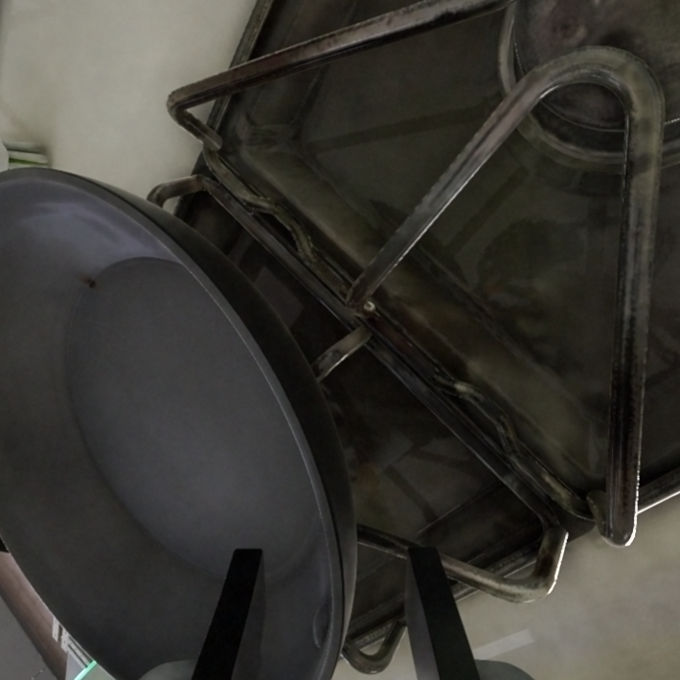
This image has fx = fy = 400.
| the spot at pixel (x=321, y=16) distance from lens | 0.15 m |
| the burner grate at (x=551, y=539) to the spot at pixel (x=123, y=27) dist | 0.28 m |
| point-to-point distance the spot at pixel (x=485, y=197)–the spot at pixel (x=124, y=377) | 0.17 m |
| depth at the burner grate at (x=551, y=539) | 0.14 m |
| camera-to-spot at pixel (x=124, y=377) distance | 0.19 m |
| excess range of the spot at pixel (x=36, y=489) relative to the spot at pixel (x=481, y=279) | 0.05 m |
